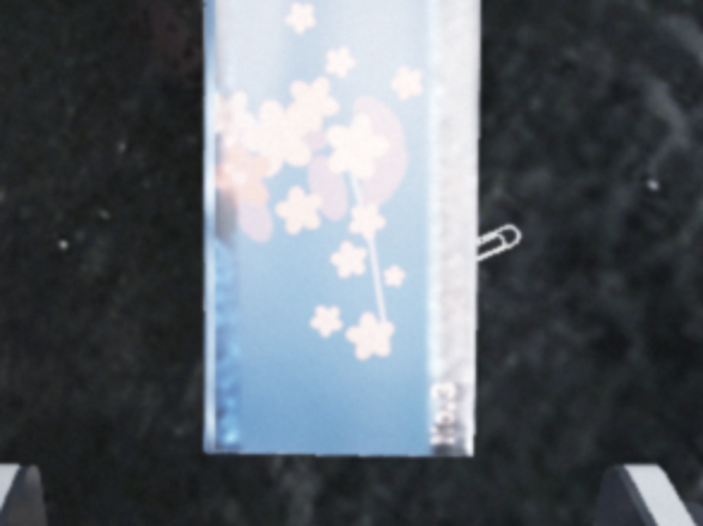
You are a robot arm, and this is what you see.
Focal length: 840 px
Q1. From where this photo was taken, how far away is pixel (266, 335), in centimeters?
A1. Approximately 15.6 cm

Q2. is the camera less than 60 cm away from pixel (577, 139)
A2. Yep

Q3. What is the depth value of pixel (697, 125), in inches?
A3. Approximately 11.9 in

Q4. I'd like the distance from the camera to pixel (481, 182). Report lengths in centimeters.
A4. Approximately 30.0 cm

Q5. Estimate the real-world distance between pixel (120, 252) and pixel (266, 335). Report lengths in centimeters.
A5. Approximately 15.5 cm

